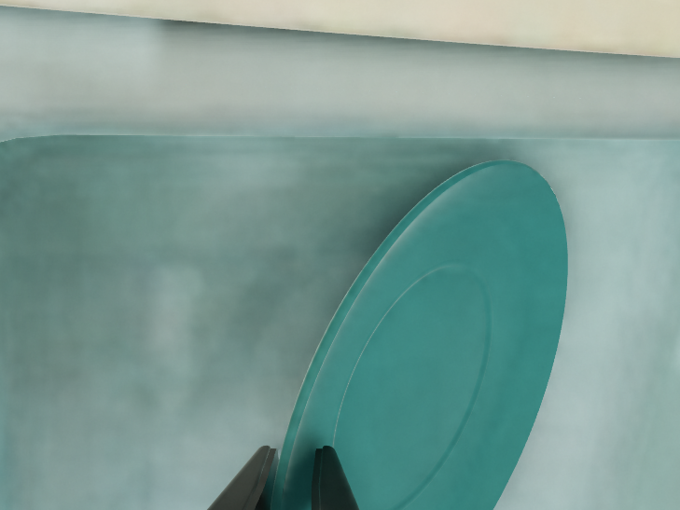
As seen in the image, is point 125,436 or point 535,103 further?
point 125,436

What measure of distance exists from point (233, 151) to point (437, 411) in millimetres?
70

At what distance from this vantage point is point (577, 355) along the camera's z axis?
0.18m

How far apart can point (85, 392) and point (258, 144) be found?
6.0 centimetres

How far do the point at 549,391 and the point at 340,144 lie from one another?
89mm

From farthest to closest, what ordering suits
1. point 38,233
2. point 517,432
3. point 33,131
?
point 517,432, point 38,233, point 33,131

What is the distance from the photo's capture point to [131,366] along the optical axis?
139mm

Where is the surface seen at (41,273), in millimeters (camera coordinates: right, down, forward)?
(-55, 3, 127)

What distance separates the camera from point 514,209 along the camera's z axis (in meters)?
0.14

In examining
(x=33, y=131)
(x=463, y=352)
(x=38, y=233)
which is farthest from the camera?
(x=463, y=352)

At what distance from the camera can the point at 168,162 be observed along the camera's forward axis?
0.421 feet

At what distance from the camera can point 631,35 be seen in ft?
0.26

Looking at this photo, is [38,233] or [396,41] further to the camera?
[38,233]

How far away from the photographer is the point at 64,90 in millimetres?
66

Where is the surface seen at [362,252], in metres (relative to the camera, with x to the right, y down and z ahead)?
(0.005, -0.001, 0.148)

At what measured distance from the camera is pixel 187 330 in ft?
0.46

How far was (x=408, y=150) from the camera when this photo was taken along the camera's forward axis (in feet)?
0.47

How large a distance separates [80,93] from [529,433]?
0.14 metres

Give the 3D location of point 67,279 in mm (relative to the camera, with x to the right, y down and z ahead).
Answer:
(-51, 5, 129)

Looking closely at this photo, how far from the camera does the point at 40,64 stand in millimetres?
65

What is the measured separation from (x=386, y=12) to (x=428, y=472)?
0.375ft

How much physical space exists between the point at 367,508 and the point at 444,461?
28mm

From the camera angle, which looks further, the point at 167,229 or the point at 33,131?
the point at 167,229
